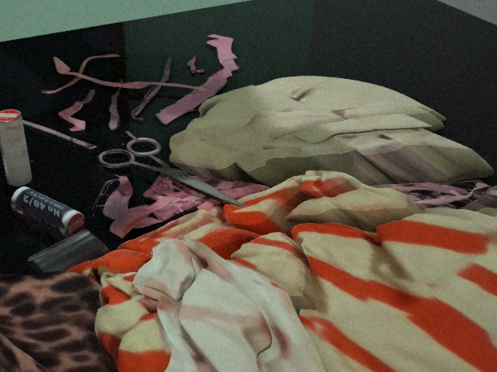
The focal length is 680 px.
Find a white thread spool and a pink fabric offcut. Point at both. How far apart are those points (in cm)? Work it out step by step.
White thread spool: at (10, 148), depth ≈ 52.7 cm
Pink fabric offcut: at (214, 81), depth ≈ 69.7 cm
Offset across the image ≈ 18.2 cm
Depth offset = 69.7 − 52.7 = 17.0 cm
Straight-line distance = √(offset across the image² + depth offset²) = √(18.2² + 17.0²) = 24.9 cm
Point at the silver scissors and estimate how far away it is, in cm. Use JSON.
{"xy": [165, 169], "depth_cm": 54.7}
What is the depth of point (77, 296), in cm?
39.0
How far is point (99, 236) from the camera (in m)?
0.49
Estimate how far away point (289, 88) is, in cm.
66.4
